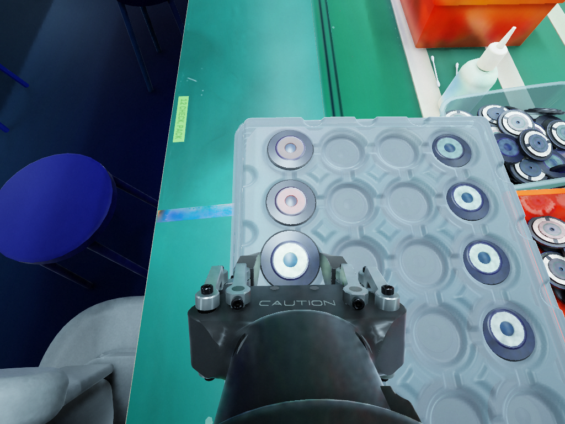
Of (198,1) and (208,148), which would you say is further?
(198,1)

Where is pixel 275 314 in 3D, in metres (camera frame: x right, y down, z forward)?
(-0.002, 0.034, 0.093)

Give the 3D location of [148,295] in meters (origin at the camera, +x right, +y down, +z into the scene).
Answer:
(-0.174, 0.109, 0.363)

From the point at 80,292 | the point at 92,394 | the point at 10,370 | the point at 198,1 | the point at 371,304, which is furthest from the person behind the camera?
the point at 80,292

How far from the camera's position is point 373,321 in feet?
0.357

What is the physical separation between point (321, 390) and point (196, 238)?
14.11 inches

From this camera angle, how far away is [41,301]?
1.089m

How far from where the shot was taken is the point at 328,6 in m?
0.589

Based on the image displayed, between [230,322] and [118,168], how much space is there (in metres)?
1.445

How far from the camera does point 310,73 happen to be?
1.687 feet

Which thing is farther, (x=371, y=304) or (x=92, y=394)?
(x=92, y=394)

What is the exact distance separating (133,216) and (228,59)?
938 millimetres

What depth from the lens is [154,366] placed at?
0.332 meters

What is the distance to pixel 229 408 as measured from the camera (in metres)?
0.063

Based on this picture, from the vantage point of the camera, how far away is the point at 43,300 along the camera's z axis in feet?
3.575

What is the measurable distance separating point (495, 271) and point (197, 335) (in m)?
0.273

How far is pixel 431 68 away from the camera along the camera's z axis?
51.6cm
